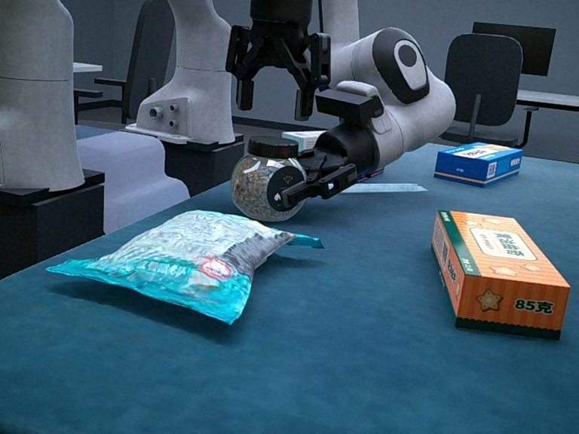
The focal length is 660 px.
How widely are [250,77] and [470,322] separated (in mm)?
439

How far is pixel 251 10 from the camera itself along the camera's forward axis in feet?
2.584

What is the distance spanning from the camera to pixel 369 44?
0.925m

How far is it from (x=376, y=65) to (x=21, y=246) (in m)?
0.529

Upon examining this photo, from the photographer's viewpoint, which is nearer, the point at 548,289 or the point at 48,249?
the point at 548,289

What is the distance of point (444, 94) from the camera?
97.0 cm

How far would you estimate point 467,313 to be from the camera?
1.889 ft

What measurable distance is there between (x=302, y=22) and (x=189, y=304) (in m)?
0.402

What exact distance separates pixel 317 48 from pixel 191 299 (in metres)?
0.366

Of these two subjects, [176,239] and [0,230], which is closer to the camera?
[176,239]

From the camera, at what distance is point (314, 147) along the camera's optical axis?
933 millimetres

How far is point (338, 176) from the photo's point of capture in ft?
2.735

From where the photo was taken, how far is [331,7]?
101.3 centimetres

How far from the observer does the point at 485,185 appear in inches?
46.37

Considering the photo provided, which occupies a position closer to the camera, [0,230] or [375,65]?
[0,230]

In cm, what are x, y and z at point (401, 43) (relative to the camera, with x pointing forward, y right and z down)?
(92.0, 15.5, -24.1)

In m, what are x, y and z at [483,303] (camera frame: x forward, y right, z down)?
(0.572, 0.167, 0.074)
